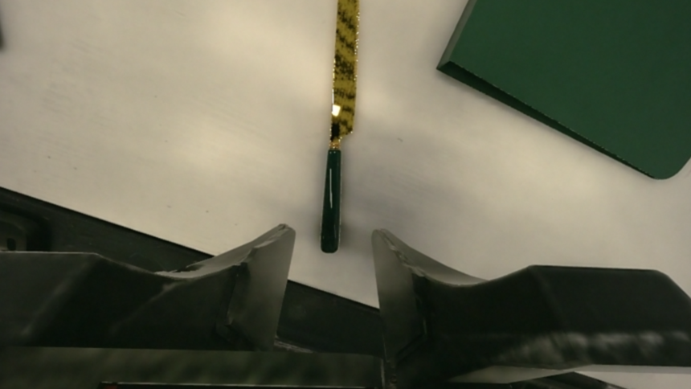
The knife at 345,63 sits 16.8 cm from the camera.
The depth of pixel 468,1 is 16.2 cm.
Pixel 468,1 and the knife at 345,63 sit about 8.6 cm from each other.
Measured from the camera, the closer of pixel 285,266 and pixel 24,112 is pixel 285,266.
Pixel 348,34 lies at roughly 16.5 cm from the camera.
Between pixel 285,266 and pixel 348,34, the distance is 15.2 cm.
